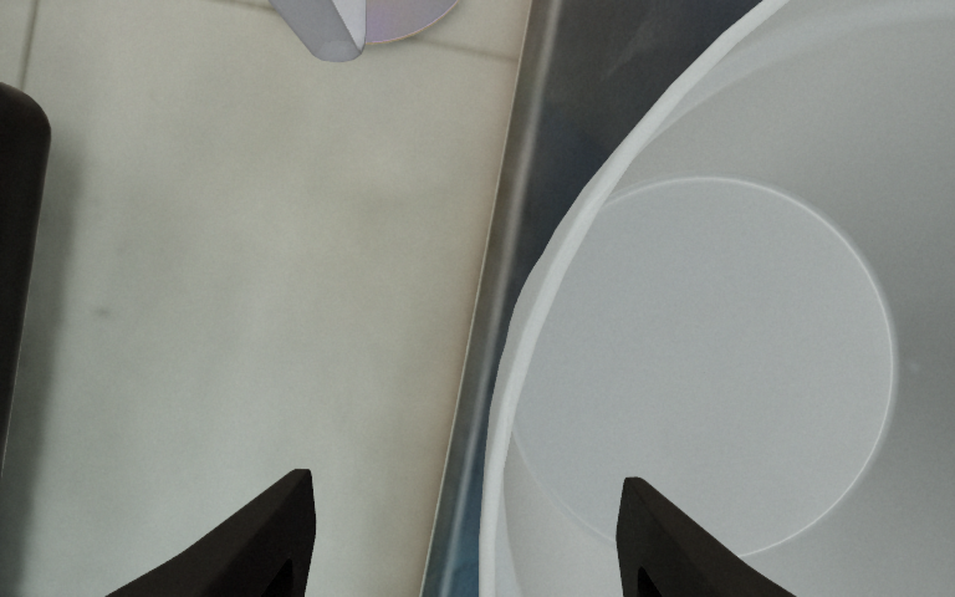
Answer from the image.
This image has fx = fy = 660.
Give the horizontal offset in the image from the fingertips to the spot at pixel x=20, y=149.
Options: right: 9.6 inches | left: 9.6 inches
left: 9.6 inches

fingers to the spot at pixel x=13, y=246 how far
Options: 7.3 inches | 51.1 inches | 14.0 inches | 26.8 inches
14.0 inches

Give the horizontal offset in the image from the fingertips to the spot at pixel x=13, y=218.
Options: right: 9.8 inches | left: 9.8 inches
left: 9.8 inches

By how much should the gripper move forward to bring its tips level with the spot at pixel x=20, y=149?
Options: 14.7 inches | 10.3 inches | 7.2 inches | 5.1 inches
10.3 inches

